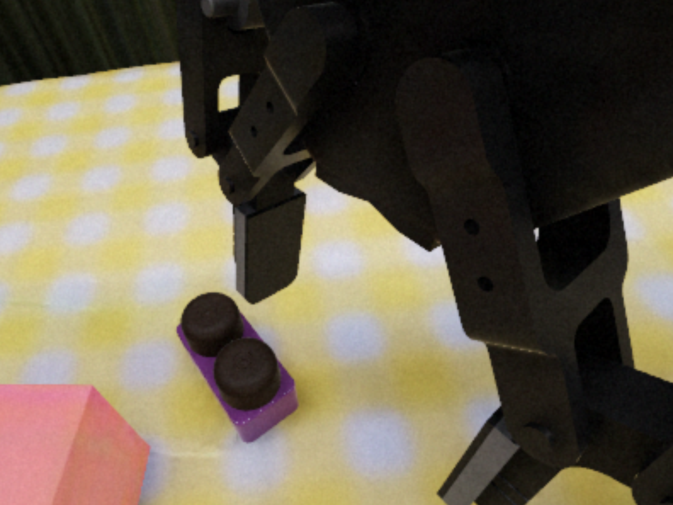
- deeper of the spot at pixel <451, 155> and the small purple brick at pixel <233, 386>: The small purple brick at pixel <233, 386>.
- deeper of the spot at pixel <189, 376> and the spot at pixel <34, 422>: The spot at pixel <189, 376>.
- deeper of the spot at pixel <124, 284> and the spot at pixel <72, 373>: The spot at pixel <124, 284>.
- deeper of the spot at pixel <104, 424> and the spot at pixel <152, 466>: The spot at pixel <152, 466>.
- range the small purple brick at pixel <233, 386> to the spot at pixel <152, 466>: 0.06 meters.
- Euclidean distance the spot at pixel <189, 376> to the spot at pixel <104, 424>: 0.07 meters.
